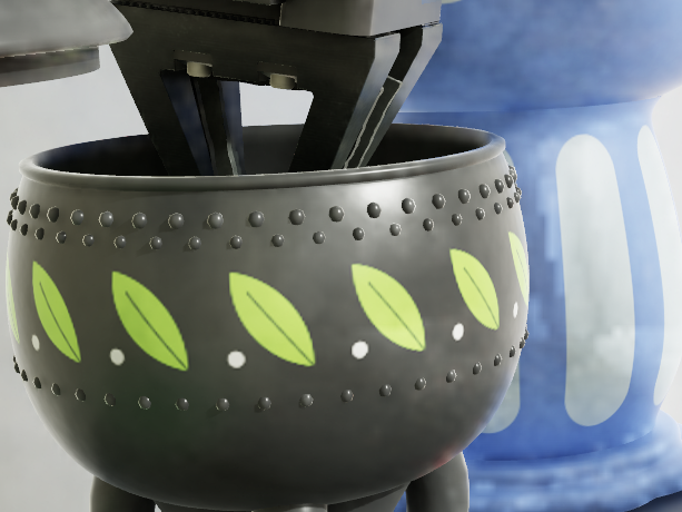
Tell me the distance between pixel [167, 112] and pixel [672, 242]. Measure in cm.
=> 20.9 cm
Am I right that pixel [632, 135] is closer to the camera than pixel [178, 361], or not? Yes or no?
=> No
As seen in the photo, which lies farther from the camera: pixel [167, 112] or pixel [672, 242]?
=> Pixel [672, 242]
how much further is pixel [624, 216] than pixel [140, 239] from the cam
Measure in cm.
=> 16.9 cm
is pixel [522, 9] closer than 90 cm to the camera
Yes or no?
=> Yes
